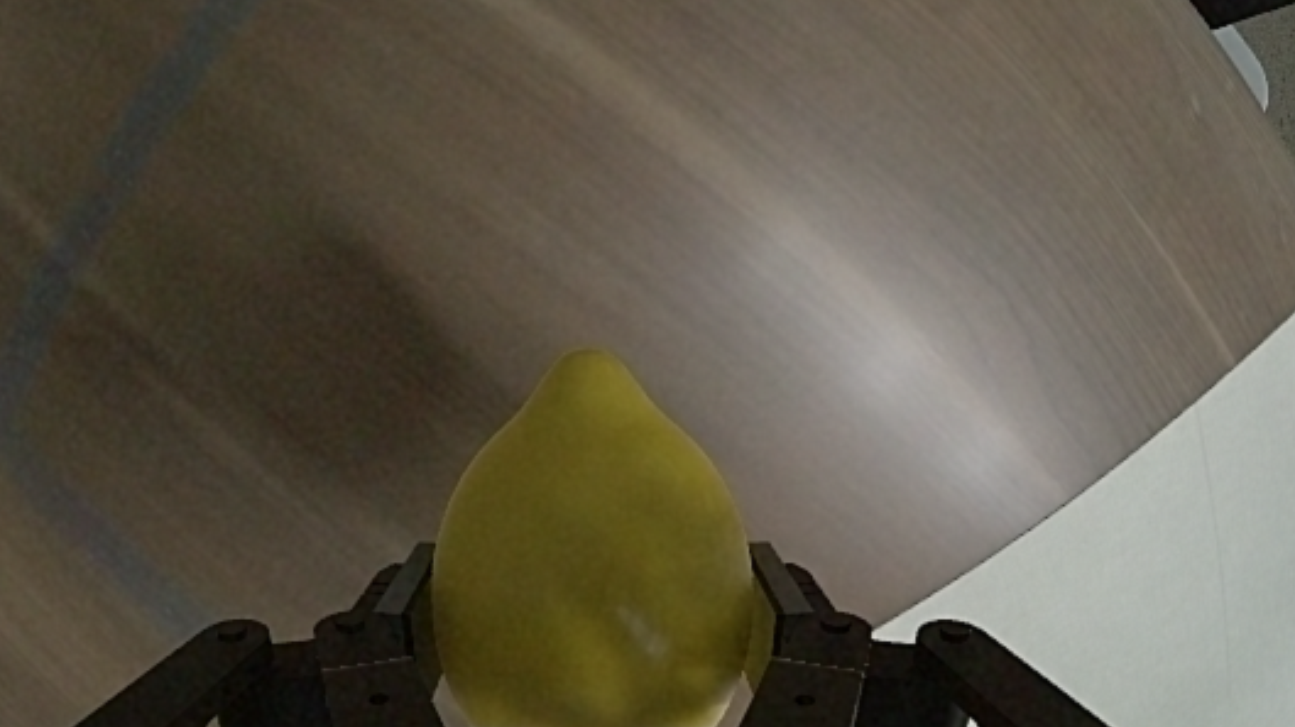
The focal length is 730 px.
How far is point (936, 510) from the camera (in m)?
0.24
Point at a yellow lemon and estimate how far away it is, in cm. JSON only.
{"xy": [623, 581], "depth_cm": 10.9}
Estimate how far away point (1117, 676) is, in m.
0.26
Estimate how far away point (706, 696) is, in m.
0.12
